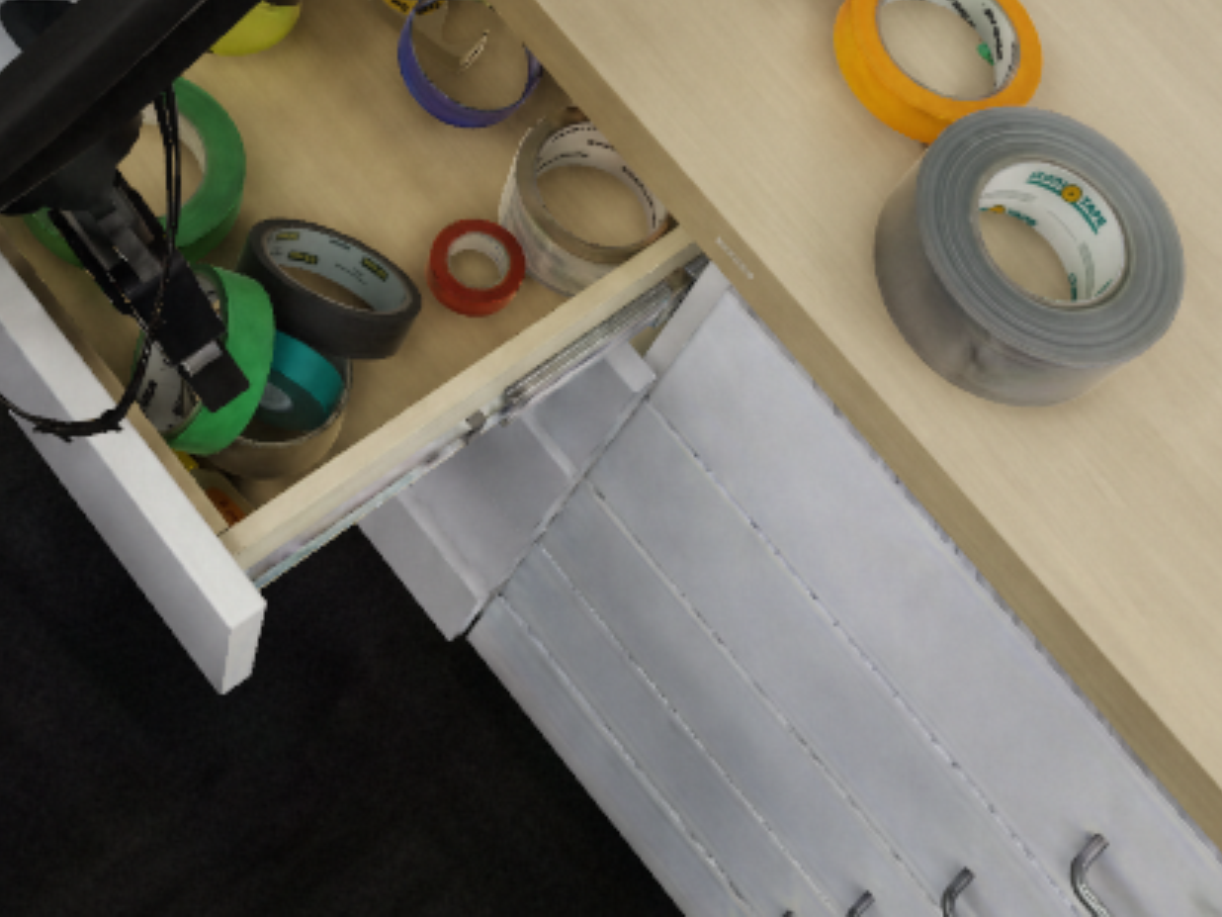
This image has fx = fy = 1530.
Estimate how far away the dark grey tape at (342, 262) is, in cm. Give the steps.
Real span ≈ 9.2 cm
Opposite edges: (243, 247), (409, 330)
Span in the image = √((409 - 243)² + (330 - 247)²) = 186 px
Distance = focal length · real span / span in the image = 1530 · 9.2 / 186 = 75.7 cm
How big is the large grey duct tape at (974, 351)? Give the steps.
Real span ≈ 14.9 cm
Opposite edges: (907, 343), (1141, 167)
Span in the image = √((1141 - 907)² + (343 - 167)²) = 293 px
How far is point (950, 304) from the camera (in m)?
0.694
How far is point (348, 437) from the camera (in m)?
0.804
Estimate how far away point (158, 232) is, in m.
0.639
